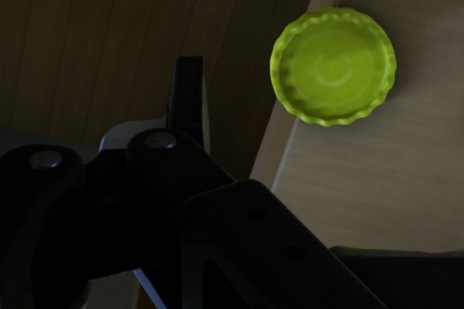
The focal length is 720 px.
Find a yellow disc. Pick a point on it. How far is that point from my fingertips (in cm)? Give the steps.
Where the fingertips would meet: at (341, 82), depth ≈ 17.4 cm
Yellow disc: at (328, 75), depth ≈ 18.6 cm
Forward = object depth - fingertip depth = 18.6 - 17.4 = 1.2 cm
Right of the fingertips ≈ -0.1 cm
Down from the fingertips ≈ -0.1 cm
Total distance = sqrt(forward^2 + right^2 + down^2) = sqrt(1.2^2 + (-0.1)^2 + (-0.1)^2) = 1.2 cm
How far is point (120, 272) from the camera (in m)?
0.121
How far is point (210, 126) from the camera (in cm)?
104.7
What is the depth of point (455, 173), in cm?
20.4
